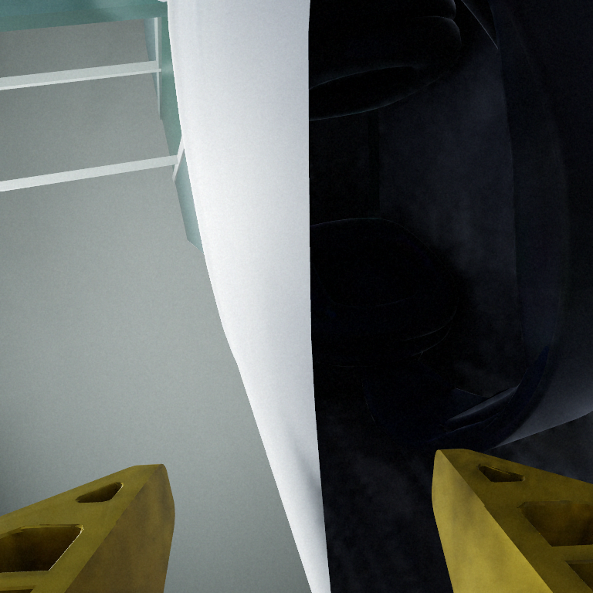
Question: Is point [357, 510] nearer to the camera than point [192, 118], or the other way round?
Answer: Point [192, 118], by the look of it.

Question: Is point [381, 63] nearer the camera than point [556, 485], or is it the reverse?
Answer: Should be point [556, 485].

Question: What's farther from the viewpoint: point [574, 204] or point [588, 373]?
Answer: That's point [588, 373].

Question: Point [543, 140] — depth? [cm]
Answer: 10.7 cm or so.

Question: I'm wondering how far point [381, 63] is from point [192, 118]. [cm]
Answer: Roughly 7.1 cm in a straight line.

